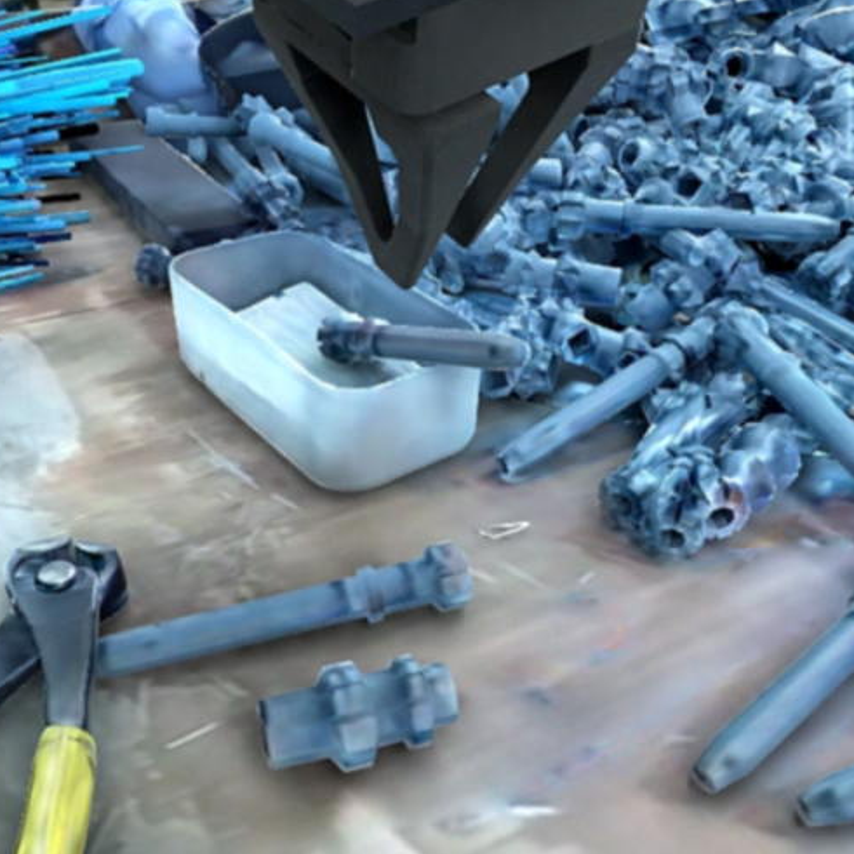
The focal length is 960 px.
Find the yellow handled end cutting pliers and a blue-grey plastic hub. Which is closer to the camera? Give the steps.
Yellow handled end cutting pliers: pixel (54, 583), depth ≈ 23.8 cm
Blue-grey plastic hub: pixel (427, 700), depth ≈ 20.7 cm
Comparison: 20.7 < 23.8
Closer to the camera: blue-grey plastic hub
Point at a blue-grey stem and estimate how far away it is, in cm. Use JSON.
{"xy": [435, 345], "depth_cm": 27.5}
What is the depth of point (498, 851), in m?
0.198
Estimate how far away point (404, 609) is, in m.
0.249
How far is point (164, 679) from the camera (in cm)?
23.5
